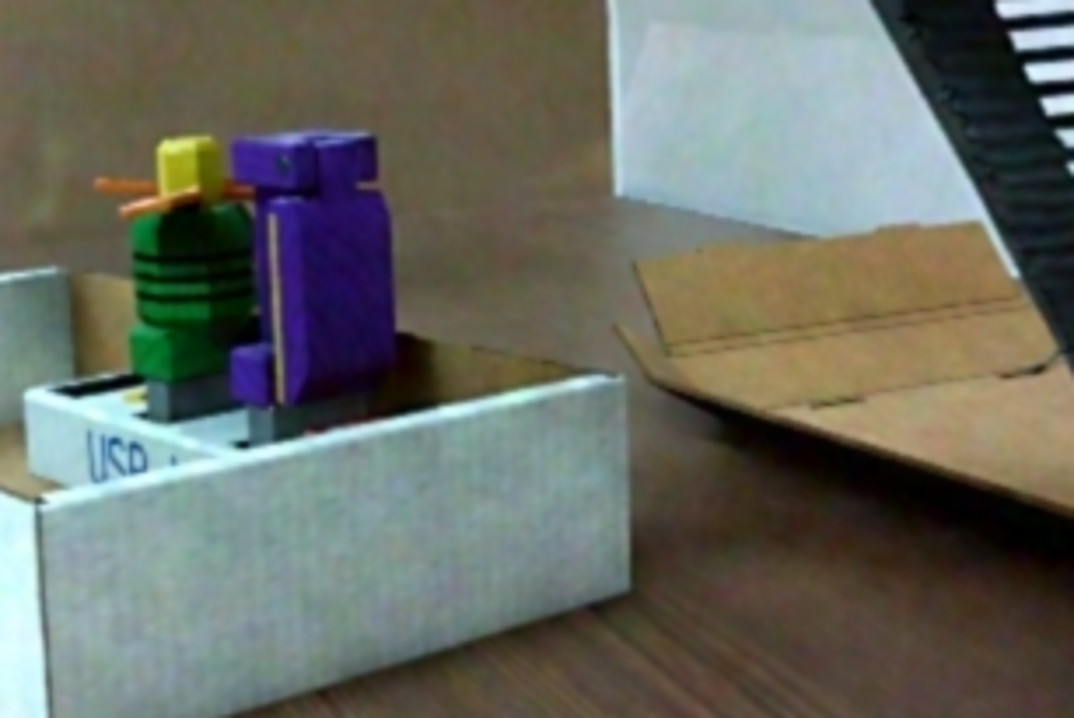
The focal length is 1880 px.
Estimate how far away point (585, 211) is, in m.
1.292
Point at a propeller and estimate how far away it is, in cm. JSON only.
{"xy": [187, 166], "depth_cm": 57.4}
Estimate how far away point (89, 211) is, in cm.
126.4
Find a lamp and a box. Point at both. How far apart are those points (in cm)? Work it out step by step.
Lamp: at (309, 218), depth ≈ 51.7 cm
Box: at (36, 621), depth ≈ 39.8 cm
Difference across the image ≈ 10.4 cm
Depth difference = 51.7 - 39.8 = 11.9 cm
Total distance = sqrt(difference across the image^2 + depth difference^2) = sqrt(10.4^2 + 11.9^2) = 15.8 cm
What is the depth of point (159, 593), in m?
0.411
